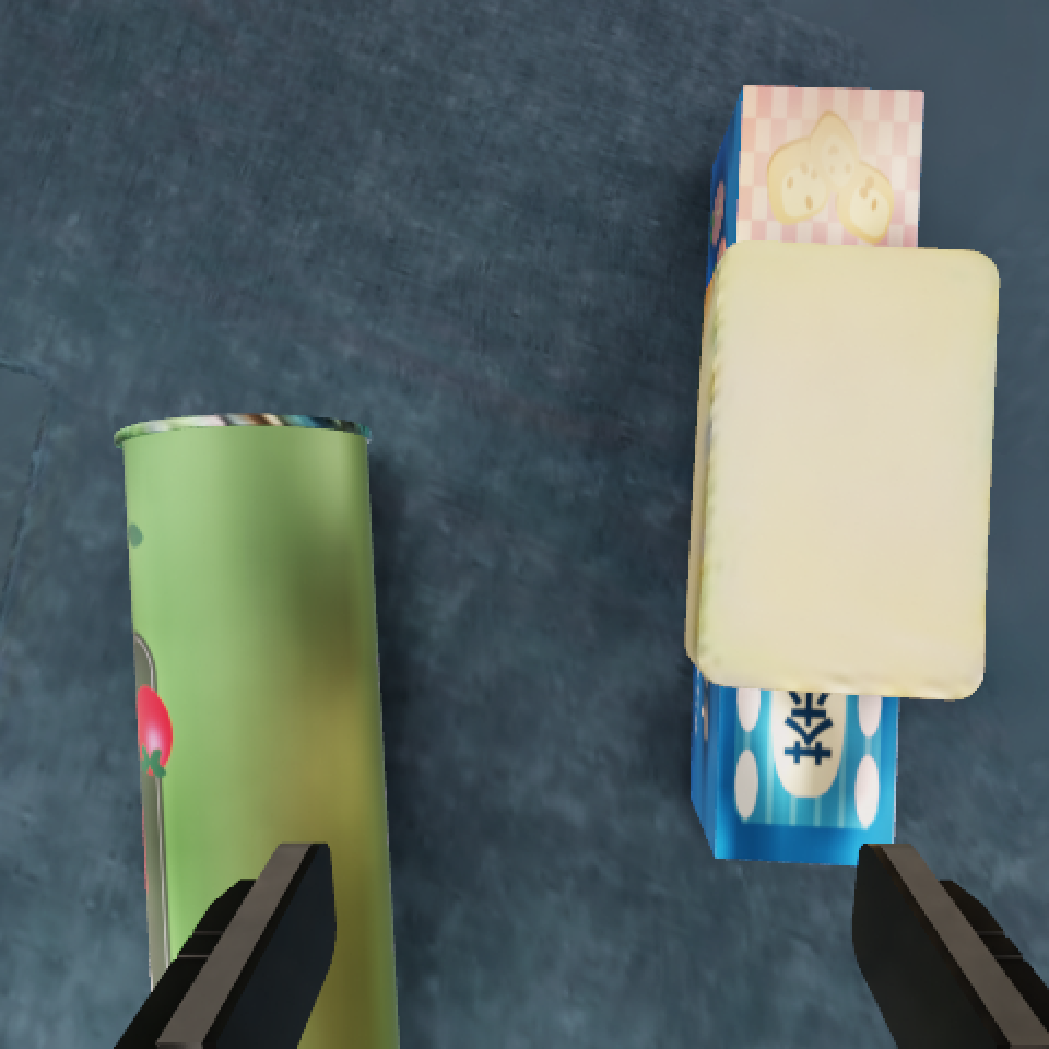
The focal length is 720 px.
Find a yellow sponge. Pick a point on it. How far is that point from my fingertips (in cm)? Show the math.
Where the fingertips would meet: at (592, 866), depth ≈ 12.3 cm
Yellow sponge: at (888, 519), depth ≈ 17.7 cm
Forward = object depth − fingertip depth = 17.7 − 12.3 = 5.4 cm
Right of the fingertips ≈ 7.5 cm
Down from the fingertips ≈ -6.0 cm
Total distance = √(forward² + right² + down²) = √(5.4² + 7.5² + (-6.0)²) = 11.0 cm
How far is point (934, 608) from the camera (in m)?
0.177
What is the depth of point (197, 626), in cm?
18.5
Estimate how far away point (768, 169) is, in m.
0.206
